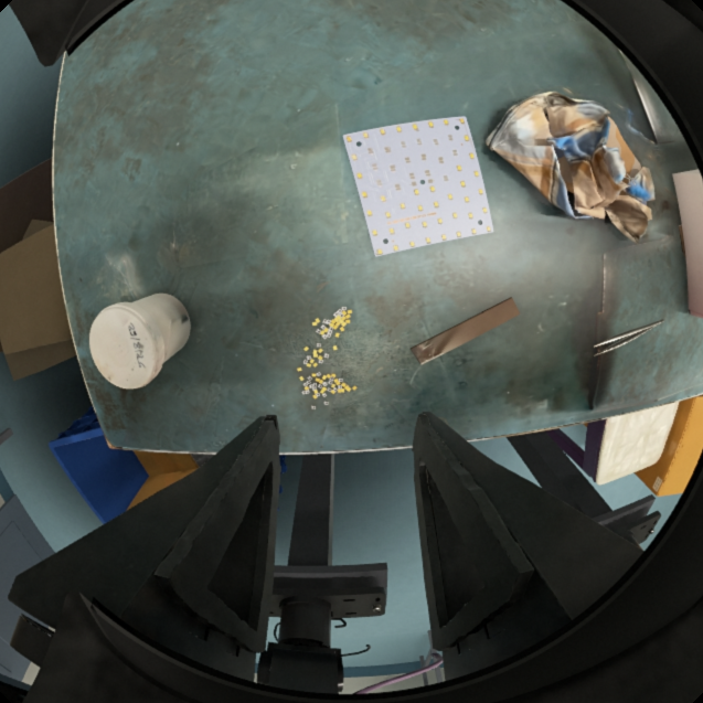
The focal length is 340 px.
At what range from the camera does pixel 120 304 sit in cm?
19.3

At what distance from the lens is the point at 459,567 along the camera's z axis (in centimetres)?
7.1

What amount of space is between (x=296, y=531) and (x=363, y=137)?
496 mm

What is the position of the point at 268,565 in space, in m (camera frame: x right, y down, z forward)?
(-0.022, 0.056, 0.075)

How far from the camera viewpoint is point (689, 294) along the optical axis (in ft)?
0.847

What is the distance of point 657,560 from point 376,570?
43.5cm

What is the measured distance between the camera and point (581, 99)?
0.637 ft

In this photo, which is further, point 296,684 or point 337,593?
point 337,593

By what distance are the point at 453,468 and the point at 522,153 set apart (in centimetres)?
24.2

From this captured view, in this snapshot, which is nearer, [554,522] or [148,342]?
[554,522]

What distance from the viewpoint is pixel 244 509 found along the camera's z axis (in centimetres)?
6.2

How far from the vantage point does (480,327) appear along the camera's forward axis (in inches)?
10.66

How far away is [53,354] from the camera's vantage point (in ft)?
2.016

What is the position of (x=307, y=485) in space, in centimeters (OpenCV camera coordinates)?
(-7.7, 23.2, 55.1)

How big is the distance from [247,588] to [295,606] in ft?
1.139

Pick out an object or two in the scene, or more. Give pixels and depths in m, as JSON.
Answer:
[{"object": "silver metal tweezers", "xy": [636, 333], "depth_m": 0.275}, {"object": "white led circuit board", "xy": [464, 202], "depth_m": 0.237}, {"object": "flat brown strip", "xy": [421, 351], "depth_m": 0.277}]

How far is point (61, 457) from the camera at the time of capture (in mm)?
547

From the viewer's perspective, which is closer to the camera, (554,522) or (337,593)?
(554,522)
